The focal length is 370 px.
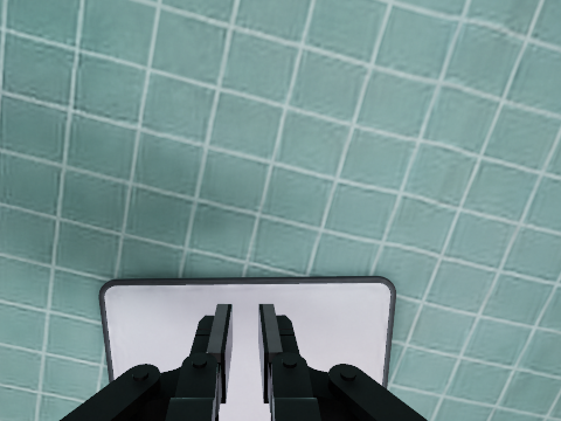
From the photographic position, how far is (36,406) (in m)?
0.295

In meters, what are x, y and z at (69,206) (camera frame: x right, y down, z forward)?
(-0.154, -0.003, 0.255)

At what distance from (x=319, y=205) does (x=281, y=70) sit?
0.317ft

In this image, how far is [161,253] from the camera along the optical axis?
0.887 feet

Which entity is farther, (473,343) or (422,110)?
(473,343)

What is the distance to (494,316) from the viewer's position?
30.7cm

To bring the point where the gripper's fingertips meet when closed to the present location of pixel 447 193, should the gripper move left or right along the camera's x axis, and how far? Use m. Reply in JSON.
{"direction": "right", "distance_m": 0.135}

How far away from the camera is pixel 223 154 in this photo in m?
0.256

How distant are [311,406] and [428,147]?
215mm

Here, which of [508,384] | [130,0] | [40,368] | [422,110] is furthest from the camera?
[508,384]

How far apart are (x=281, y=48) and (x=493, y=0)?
138 millimetres

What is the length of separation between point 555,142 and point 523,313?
0.134 metres

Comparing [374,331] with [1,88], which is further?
[374,331]

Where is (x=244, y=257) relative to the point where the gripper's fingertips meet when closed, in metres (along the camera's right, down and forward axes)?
(-0.012, -0.017, 0.115)

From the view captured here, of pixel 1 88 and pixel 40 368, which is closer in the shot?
pixel 1 88

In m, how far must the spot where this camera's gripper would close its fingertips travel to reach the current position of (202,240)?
0.121

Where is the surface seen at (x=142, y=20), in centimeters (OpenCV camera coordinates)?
(-8.9, -12.2, 23.0)

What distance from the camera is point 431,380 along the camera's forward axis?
318 millimetres

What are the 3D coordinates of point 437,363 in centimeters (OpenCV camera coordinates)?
(12.8, 12.5, 31.4)

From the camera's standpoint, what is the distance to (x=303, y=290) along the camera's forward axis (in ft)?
0.926

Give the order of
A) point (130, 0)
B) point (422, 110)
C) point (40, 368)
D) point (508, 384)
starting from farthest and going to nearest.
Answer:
point (508, 384), point (40, 368), point (422, 110), point (130, 0)

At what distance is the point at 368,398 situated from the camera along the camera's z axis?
112mm

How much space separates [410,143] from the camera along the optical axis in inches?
10.45

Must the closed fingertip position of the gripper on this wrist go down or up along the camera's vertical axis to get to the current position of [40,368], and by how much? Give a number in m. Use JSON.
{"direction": "down", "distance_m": 0.077}

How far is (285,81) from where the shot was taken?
24.7cm

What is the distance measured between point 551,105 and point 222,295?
0.265 metres

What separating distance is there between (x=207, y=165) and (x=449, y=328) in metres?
0.229
